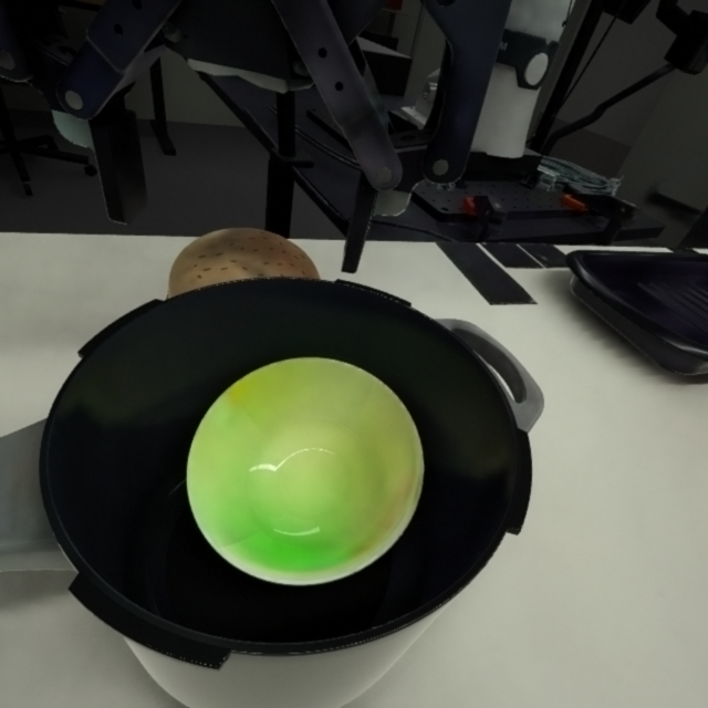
I need to know: is the black baking tray at (672, 298) over 0.85 metres from the camera?
no
What depth does the camera see the light green bowl at (302, 429) at? (in m) Use a full sentence.
The distance between the lens and the light green bowl at (302, 429) is 0.183 metres.
Of the point at (118, 385) and the point at (37, 537), which sits deeper in the scene? Use a full sentence.
Of the point at (118, 385) and the point at (37, 537), the one farther from the camera is the point at (118, 385).
